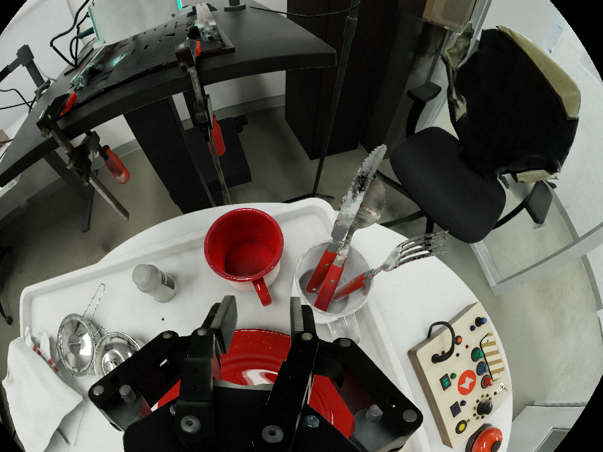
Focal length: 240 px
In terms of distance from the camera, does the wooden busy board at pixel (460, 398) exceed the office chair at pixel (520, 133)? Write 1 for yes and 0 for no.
0

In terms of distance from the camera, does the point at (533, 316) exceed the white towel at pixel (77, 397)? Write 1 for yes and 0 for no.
1

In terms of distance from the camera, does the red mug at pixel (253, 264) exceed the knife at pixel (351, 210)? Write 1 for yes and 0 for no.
1

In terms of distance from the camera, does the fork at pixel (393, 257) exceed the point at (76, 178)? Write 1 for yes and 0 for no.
0

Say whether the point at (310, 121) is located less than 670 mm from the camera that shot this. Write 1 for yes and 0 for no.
0

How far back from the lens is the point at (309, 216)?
0.371 m

